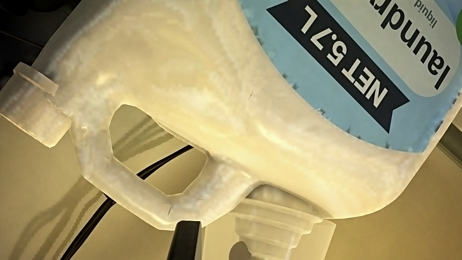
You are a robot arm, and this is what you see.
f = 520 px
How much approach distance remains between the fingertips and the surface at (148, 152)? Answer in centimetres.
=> Around 37.2 centimetres to go.
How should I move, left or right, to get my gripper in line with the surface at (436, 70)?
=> Should be right.
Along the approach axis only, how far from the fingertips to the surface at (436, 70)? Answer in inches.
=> About 5.5 inches.
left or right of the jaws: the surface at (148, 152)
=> My answer: left.
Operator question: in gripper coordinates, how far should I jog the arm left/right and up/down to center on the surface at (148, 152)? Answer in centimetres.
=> You'd move 12.3 centimetres to the left and 9.3 centimetres down.
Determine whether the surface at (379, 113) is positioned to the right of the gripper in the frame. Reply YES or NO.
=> YES.
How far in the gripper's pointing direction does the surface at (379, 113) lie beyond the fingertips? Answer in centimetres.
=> About 11.8 centimetres along the axis.
